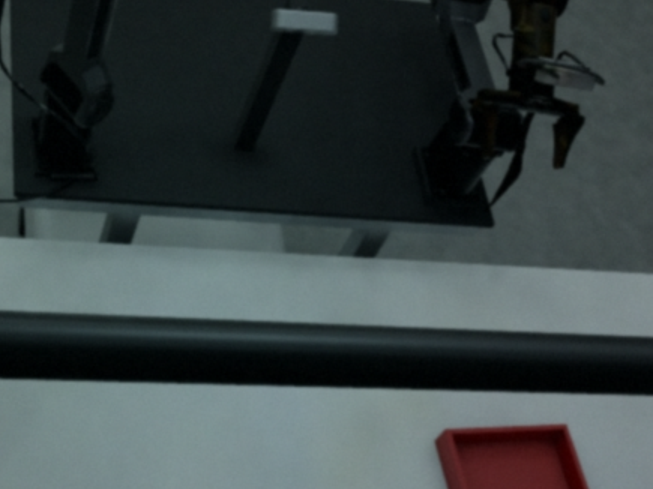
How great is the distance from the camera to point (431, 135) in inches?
77.63

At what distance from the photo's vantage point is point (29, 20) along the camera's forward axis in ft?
6.022

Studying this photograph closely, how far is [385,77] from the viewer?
6.615ft

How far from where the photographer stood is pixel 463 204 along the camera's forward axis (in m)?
1.892

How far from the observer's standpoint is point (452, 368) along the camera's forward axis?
0.454 m

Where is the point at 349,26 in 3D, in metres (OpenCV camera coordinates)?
(0.037, -0.369, 2.060)

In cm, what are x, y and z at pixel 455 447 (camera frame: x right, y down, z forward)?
(17.9, 28.3, 168.6)

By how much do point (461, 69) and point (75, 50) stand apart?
624mm

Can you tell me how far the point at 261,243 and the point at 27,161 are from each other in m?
0.844

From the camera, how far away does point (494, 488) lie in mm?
1711

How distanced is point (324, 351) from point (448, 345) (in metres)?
0.050

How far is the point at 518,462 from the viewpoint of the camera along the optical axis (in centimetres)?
174.9

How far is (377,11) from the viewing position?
2106mm

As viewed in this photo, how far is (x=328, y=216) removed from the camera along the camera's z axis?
71.37 inches

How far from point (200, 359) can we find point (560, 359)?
0.143 meters

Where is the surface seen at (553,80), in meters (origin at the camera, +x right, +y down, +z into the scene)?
(0.295, -0.215, 1.617)

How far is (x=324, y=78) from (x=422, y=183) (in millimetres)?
245
